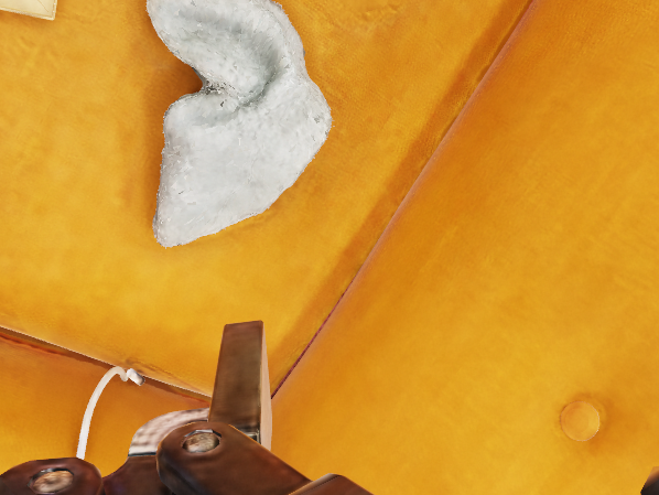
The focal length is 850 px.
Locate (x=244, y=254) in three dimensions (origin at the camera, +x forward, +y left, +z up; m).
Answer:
(0.640, 0.064, -0.005)

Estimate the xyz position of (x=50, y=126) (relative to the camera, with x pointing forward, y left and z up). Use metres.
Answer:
(0.561, 0.184, 0.080)

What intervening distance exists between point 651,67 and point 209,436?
0.466 meters

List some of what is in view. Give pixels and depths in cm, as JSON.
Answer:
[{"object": "white cable", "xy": [104, 381], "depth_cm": 61.0}]

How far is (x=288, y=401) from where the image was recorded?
64.2cm

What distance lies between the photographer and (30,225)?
0.583m

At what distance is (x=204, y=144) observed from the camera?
0.530 meters

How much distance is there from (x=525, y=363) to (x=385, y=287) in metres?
0.126

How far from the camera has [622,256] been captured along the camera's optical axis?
49.4cm

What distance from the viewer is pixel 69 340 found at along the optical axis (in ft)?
2.091

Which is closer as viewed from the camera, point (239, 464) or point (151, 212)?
point (239, 464)

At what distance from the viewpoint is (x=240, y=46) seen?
53.2 cm

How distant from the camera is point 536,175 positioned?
1.780 feet

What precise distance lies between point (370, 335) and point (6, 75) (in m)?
0.295

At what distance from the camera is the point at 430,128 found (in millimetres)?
655

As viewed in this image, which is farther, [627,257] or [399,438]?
[399,438]

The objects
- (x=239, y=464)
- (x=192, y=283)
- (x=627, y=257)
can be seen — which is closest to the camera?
(x=239, y=464)

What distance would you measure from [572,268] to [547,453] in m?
0.109
